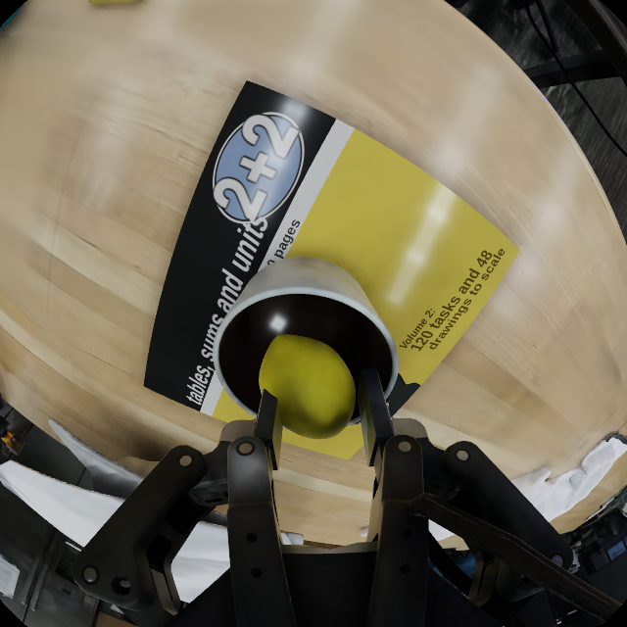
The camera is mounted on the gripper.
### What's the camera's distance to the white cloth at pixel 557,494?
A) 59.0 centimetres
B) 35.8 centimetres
B)

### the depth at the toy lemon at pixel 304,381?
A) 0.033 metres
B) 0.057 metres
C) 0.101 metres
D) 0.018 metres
C)

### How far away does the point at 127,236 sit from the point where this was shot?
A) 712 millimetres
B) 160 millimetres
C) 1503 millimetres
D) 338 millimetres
B)

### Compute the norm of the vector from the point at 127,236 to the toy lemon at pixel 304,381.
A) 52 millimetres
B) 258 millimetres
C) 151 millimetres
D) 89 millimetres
C)

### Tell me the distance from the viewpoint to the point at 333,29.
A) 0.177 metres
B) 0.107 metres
B)

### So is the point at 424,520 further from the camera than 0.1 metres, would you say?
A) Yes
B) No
B)

